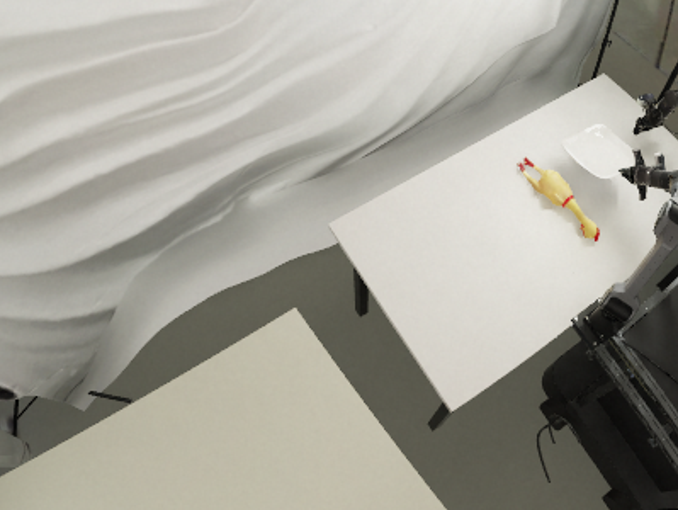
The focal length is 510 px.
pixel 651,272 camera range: 1.09m.
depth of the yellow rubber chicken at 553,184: 1.52m.
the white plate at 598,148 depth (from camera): 1.52m.
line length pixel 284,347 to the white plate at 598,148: 1.19m.
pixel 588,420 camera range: 1.70m.
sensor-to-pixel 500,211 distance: 1.55m.
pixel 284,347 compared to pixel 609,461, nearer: Pixel 284,347.
